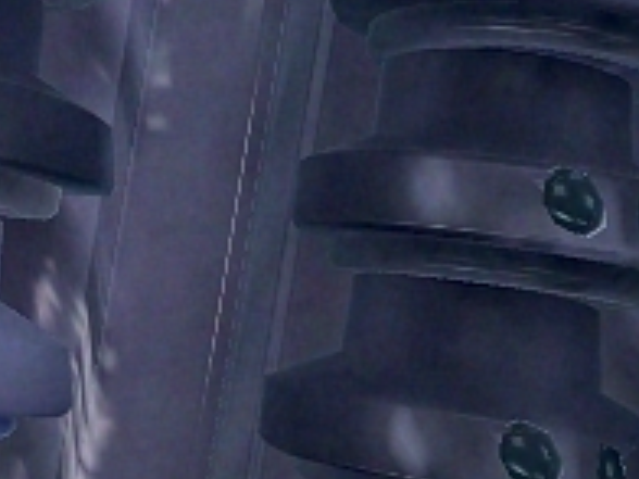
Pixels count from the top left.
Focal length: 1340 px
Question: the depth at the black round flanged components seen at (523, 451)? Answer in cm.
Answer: approximately 10.7cm

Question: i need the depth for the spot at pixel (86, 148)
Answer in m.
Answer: approximately 0.114m

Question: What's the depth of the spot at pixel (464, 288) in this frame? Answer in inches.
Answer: approximately 4.6in

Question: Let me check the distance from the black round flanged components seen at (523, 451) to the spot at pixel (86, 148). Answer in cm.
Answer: approximately 4.4cm

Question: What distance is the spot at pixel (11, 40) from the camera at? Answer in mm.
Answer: approximately 116mm

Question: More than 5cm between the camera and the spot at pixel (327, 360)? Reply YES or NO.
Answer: YES

